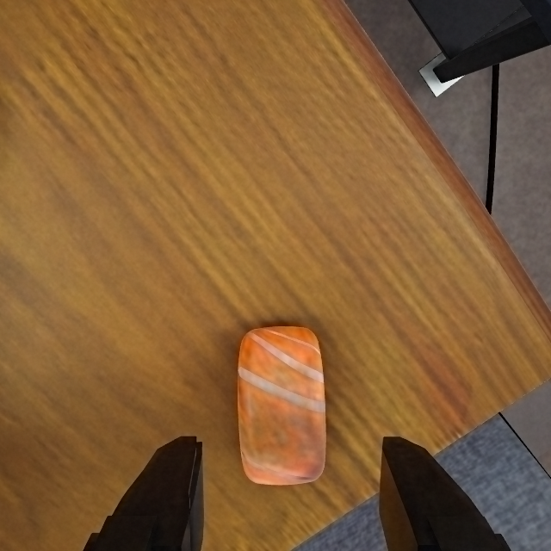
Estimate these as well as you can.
depth order the salmon sushi at (287,416) vs point (3,370) - farther: point (3,370)
estimated 3D distance, point (471,351) to the salmon sushi at (287,416) (m): 0.078
which farther point (238,495) or point (174,101): point (238,495)
point (223,203) range from camera (m): 0.198
